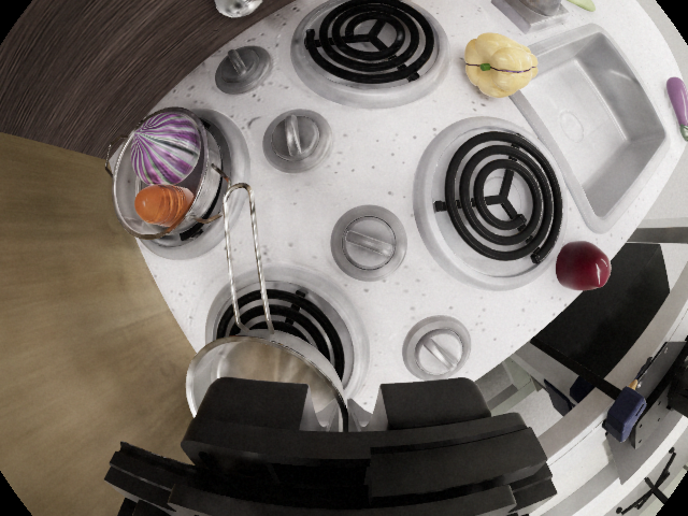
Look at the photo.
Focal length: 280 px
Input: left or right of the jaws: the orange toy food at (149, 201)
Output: left
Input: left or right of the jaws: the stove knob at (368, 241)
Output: right
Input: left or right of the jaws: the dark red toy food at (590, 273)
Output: right
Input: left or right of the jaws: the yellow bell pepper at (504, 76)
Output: right
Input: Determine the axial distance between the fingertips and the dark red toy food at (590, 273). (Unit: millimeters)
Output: 27 millimeters
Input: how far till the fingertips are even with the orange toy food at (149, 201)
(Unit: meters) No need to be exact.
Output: 0.03 meters
